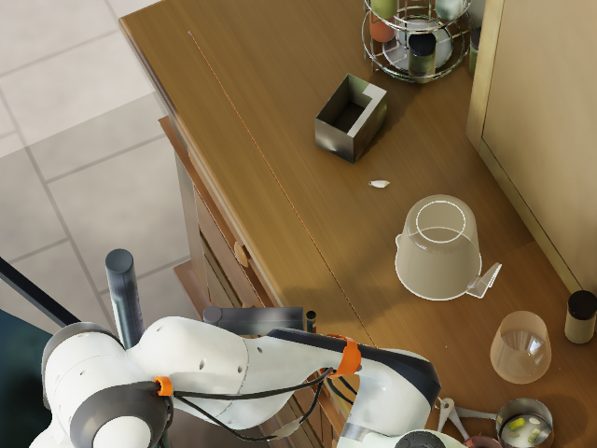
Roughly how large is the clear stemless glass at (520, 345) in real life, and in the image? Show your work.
Physical size: about 10.7 cm
Edge pixels: (520, 311), (520, 383)
Apparent size = 383 - 311 = 72 px
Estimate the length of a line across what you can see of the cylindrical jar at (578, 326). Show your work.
Physical size: about 4.3 cm
Edge pixels: (565, 324), (594, 329)
Apparent size = sqrt((594 - 565)^2 + (329 - 324)^2) = 29 px
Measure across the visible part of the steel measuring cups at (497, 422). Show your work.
Physical size: about 16.7 cm
Edge pixels: (438, 422), (553, 422)
Apparent size = 553 - 438 = 115 px
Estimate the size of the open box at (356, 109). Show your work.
Physical size: about 12.8 cm
Edge pixels: (327, 151), (374, 85)
Apparent size = sqrt((374 - 327)^2 + (151 - 85)^2) = 81 px
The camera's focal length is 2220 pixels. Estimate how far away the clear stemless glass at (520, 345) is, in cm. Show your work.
Depth = focal length * physical size / apparent size = 2220 * 10.7 / 72 = 329.9 cm
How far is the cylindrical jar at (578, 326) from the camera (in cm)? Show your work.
Depth = focal length * physical size / apparent size = 2220 * 4.3 / 29 = 329.2 cm
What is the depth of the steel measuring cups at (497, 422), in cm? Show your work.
Depth = focal length * physical size / apparent size = 2220 * 16.7 / 115 = 322.4 cm
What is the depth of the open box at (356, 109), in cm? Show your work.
Depth = focal length * physical size / apparent size = 2220 * 12.8 / 81 = 350.8 cm
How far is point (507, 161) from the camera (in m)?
3.376
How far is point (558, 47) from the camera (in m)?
3.046
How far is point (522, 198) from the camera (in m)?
3.376
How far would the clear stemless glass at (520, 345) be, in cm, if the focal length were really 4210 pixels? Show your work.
Depth = focal length * physical size / apparent size = 4210 * 10.7 / 72 = 625.7 cm
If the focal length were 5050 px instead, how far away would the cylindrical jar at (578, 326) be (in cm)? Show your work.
Depth = focal length * physical size / apparent size = 5050 * 4.3 / 29 = 748.8 cm
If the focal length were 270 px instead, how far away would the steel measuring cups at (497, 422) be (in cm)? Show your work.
Depth = focal length * physical size / apparent size = 270 * 16.7 / 115 = 39.2 cm
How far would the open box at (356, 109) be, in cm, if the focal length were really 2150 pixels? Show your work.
Depth = focal length * physical size / apparent size = 2150 * 12.8 / 81 = 339.8 cm
